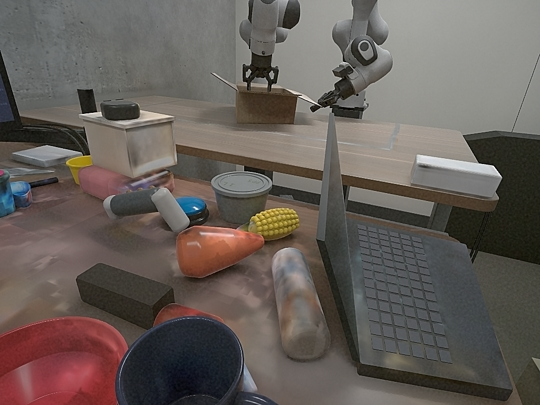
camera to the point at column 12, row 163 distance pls 84 cm or so.
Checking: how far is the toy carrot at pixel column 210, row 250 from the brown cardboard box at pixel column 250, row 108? Roughly 77 cm in a straight line.
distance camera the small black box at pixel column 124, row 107 59 cm or so.
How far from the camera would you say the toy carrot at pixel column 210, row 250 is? I'd estimate 41 cm.
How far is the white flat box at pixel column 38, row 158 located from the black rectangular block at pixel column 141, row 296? roughly 71 cm
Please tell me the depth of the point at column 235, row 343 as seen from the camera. The camera is 23 cm from the point at column 235, row 343.
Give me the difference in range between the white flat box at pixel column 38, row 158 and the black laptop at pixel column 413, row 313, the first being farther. Estimated 45 cm.
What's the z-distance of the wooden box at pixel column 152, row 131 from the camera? It's about 63 cm away.
